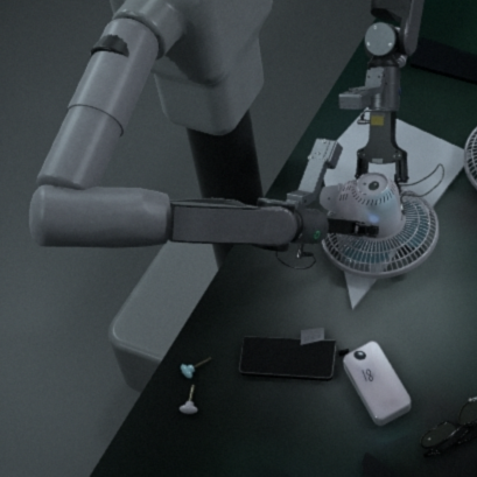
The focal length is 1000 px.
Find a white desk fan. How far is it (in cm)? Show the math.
Pixel: (353, 201)
Endpoints: (379, 172), (391, 277)
Span in the image = sqrt((391 - 379)^2 + (277 - 172)^2) = 106 px
Physical span ≈ 18.4 cm
Distance = focal length * physical span / span in the image = 1000 * 18.4 / 106 = 173.6 cm
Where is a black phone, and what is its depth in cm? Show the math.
Pixel: (294, 362)
Endpoints: (241, 349), (334, 355)
Span in the image = sqrt((334 - 241)^2 + (355 - 349)^2) = 93 px
Physical span ≈ 15.9 cm
Distance = focal length * physical span / span in the image = 1000 * 15.9 / 93 = 171.0 cm
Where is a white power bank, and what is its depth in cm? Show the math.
Pixel: (373, 369)
Endpoints: (357, 348), (396, 417)
Span in the image = sqrt((396 - 357)^2 + (417 - 348)^2) = 79 px
Physical span ≈ 13.5 cm
Distance = focal length * physical span / span in the image = 1000 * 13.5 / 79 = 170.9 cm
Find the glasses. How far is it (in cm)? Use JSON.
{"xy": [471, 411], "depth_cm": 157.2}
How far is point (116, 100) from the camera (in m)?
1.474
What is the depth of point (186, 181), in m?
3.010
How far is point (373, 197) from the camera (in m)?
1.714
